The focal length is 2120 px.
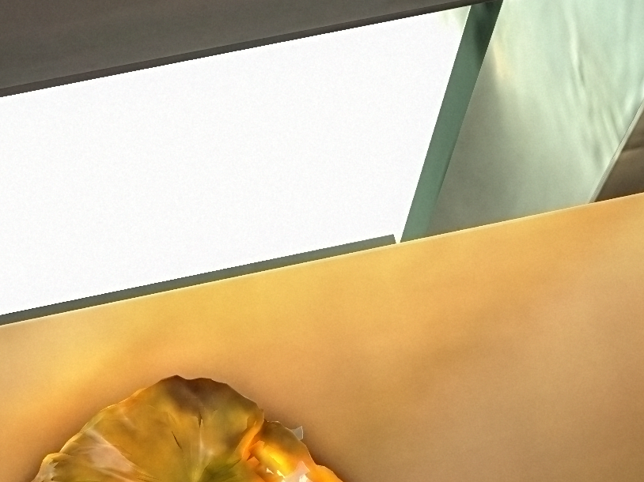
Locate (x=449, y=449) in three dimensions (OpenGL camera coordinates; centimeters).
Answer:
(5.9, -9.7, -98.7)

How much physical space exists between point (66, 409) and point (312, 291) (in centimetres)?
12.9

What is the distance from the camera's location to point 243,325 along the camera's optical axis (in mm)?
1000

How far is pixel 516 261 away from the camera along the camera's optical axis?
102.0cm

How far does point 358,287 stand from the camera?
1011 millimetres

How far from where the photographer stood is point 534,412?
0.995 m

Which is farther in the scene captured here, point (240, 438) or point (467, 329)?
point (467, 329)

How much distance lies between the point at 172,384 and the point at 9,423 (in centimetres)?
8.8

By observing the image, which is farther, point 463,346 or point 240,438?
point 463,346

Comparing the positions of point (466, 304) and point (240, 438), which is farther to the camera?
point (466, 304)

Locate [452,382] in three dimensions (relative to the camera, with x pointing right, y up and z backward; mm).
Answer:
(61, -67, -998)

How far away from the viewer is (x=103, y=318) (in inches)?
39.25

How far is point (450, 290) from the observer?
1.013m

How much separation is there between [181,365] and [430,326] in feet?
0.392

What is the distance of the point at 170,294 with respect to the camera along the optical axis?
100.3cm

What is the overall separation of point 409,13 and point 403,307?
0.195m

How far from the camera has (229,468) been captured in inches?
37.33

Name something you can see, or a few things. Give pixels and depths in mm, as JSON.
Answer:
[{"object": "crumpled wrapper", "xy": [170, 438], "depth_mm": 942}]
